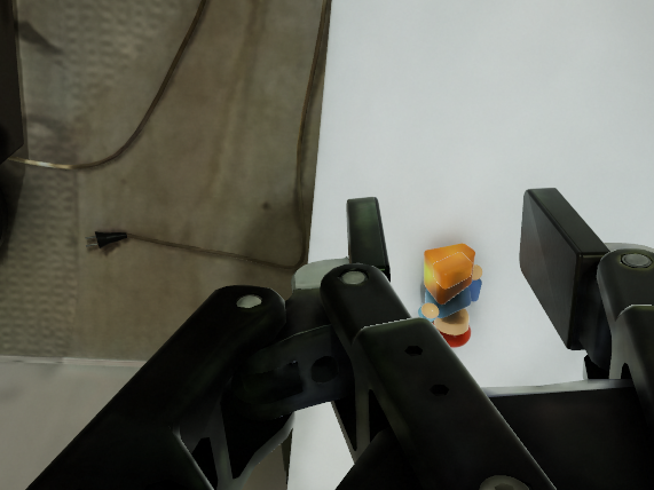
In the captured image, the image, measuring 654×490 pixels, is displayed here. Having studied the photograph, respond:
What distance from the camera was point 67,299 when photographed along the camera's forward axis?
108.2 centimetres

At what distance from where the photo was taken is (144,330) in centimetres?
111.0

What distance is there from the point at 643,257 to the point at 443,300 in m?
0.104

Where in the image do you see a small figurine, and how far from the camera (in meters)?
(443, 294), 0.225 meters

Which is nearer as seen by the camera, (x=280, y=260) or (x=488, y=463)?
(x=488, y=463)

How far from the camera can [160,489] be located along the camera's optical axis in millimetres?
84

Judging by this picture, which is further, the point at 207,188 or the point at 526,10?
the point at 207,188

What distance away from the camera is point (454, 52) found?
20.6 cm

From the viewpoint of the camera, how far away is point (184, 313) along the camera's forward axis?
1099 mm

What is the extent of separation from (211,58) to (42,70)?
0.220 meters

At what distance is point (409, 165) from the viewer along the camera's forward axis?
0.724 feet

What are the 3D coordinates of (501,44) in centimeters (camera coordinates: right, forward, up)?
(5.0, 20.6, 5.8)

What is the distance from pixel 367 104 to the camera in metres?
0.212

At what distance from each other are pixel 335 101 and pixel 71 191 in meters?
0.876

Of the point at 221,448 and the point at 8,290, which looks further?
the point at 8,290

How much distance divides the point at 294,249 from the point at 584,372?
92.7 centimetres

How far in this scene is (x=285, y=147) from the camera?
0.990m

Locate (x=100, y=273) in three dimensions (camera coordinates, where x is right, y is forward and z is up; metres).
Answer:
(-0.337, 1.065, -0.042)
